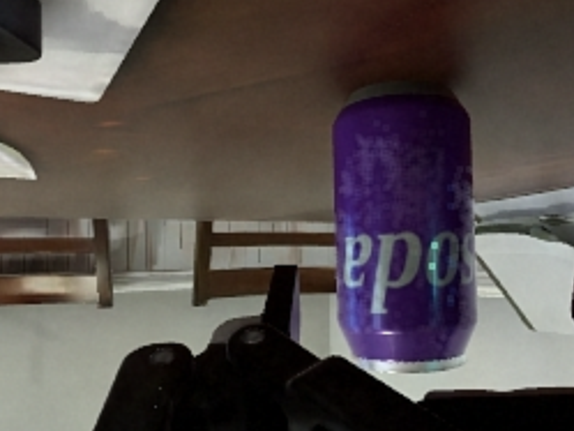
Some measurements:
So which is further, the purple can seen at column 429, row 203 or the chair seen at column 10, row 291? Reply in plain English.
Looks like the chair.
Is the surface at column 469, row 303 more remote from the camera than the surface at column 337, row 38? (Y/N)
Y
From this vantage point, how far off is the surface at column 190, row 141? Give it in inches. Reply in plain English.
Around 13.4 inches.
Is it the surface at column 519, row 61 or the surface at column 137, row 227 that's closer to the camera? Reply in plain English.
The surface at column 519, row 61 is closer.
